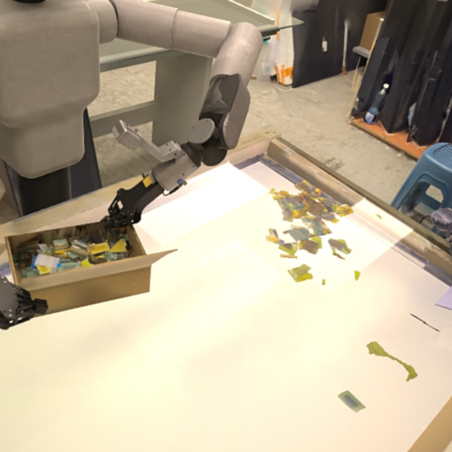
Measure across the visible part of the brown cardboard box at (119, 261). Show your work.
True size ≈ 23.6 cm
Opposite edges: (21, 283), (177, 249)
Size in the image = √((177 - 21)² + (283 - 249)²) = 160 px
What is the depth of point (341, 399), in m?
0.90
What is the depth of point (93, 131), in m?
2.59
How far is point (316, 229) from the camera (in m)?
1.23
